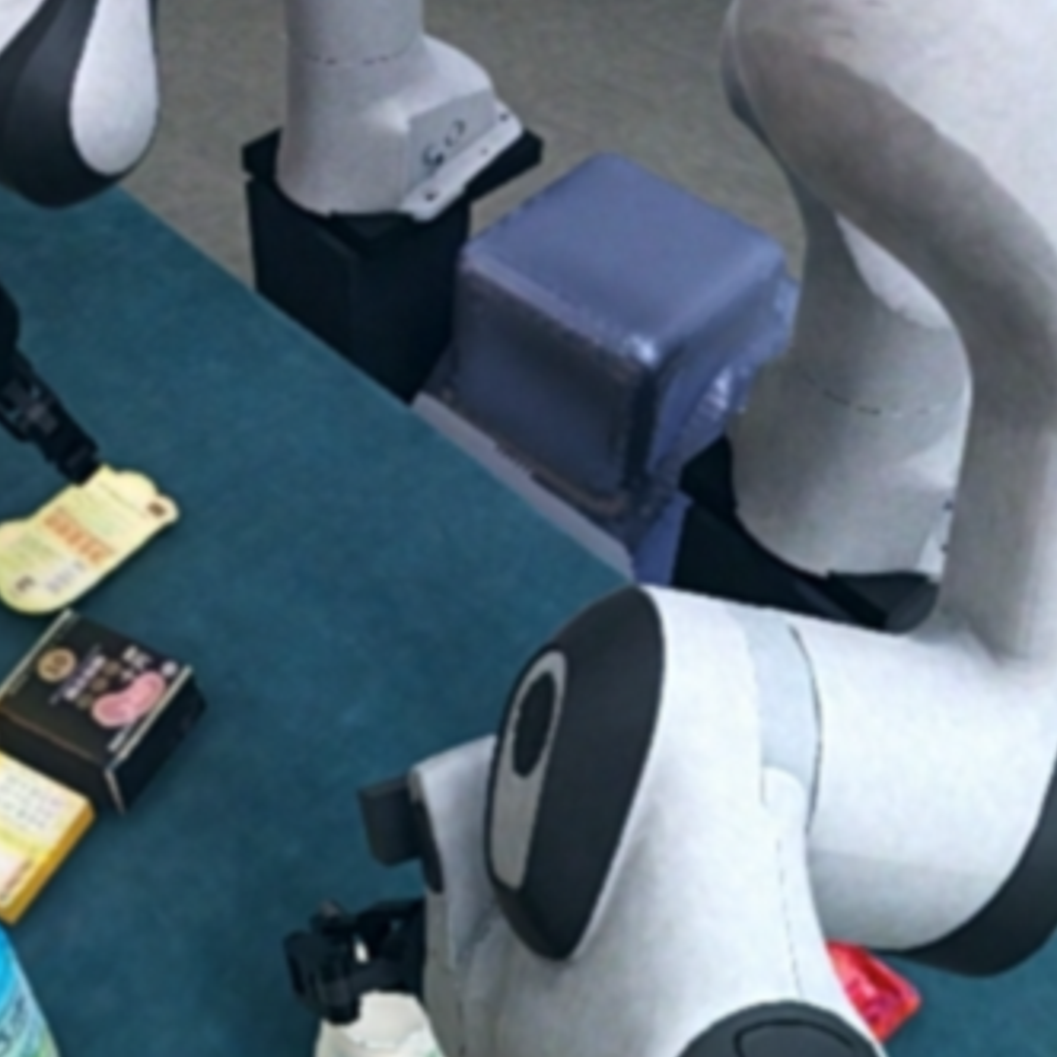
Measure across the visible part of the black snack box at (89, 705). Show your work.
Actual span ~ 10.4 cm
Endpoints: (19, 666), (172, 751)
Apparent span = sqrt((172 - 19)**2 + (751 - 666)**2) = 175 px
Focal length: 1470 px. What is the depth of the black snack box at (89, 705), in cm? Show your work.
Distance = focal length * actual span / apparent span = 1470 * 10.4 / 175 = 87.4 cm
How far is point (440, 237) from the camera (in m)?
1.288
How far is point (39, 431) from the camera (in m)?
0.817
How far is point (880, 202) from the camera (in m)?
0.403
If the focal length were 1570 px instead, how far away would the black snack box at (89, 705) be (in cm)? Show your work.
Distance = focal length * actual span / apparent span = 1570 * 10.4 / 175 = 93.3 cm
